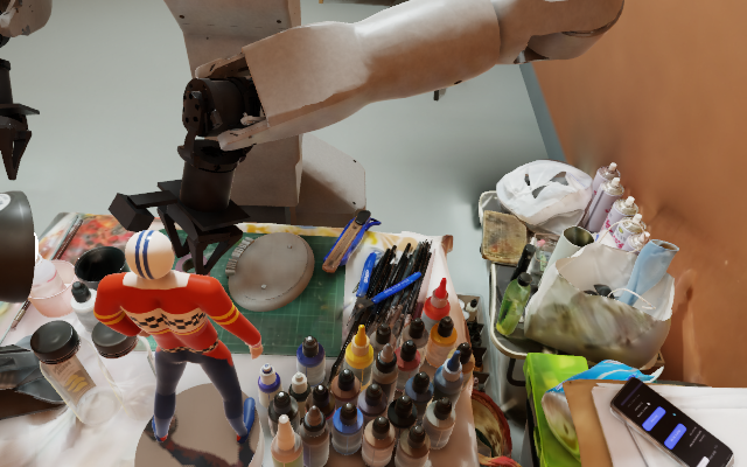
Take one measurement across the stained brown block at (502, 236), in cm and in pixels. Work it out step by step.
Real span ≈ 12.8 cm
Opposite edges: (482, 236), (526, 238)
Span in pixels = √((526 - 482)² + (238 - 236)²) = 44 px
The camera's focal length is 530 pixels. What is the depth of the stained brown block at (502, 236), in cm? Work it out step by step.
Depth = focal length × real span / span in pixels = 530 × 12.8 / 44 = 154.2 cm
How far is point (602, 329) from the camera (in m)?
1.167
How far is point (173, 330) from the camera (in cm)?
41.4
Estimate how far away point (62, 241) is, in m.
0.802
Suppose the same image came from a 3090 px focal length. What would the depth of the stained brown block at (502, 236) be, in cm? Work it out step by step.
Depth = focal length × real span / span in pixels = 3090 × 12.8 / 44 = 898.9 cm
